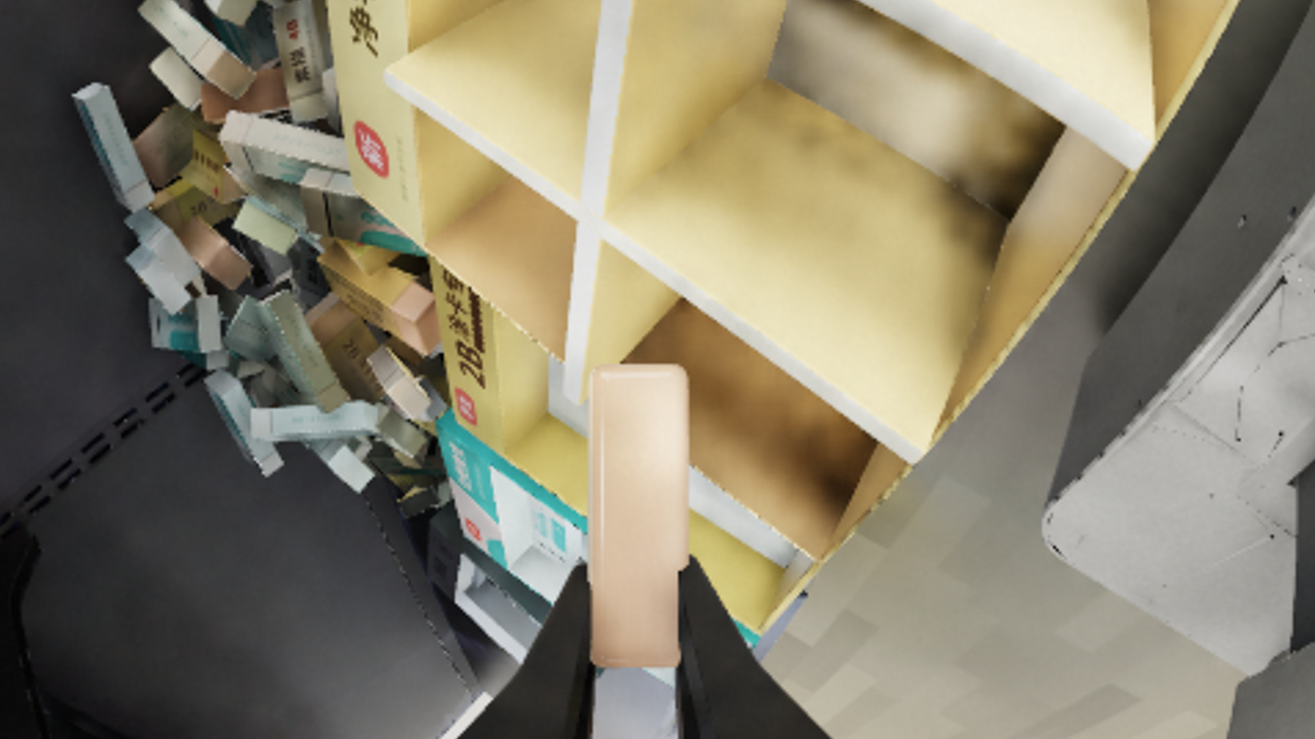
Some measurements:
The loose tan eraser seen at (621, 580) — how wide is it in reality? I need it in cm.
approx. 1.6 centimetres
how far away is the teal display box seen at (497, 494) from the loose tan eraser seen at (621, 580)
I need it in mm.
approx. 226 millimetres
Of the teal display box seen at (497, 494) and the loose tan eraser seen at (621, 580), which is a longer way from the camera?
the teal display box
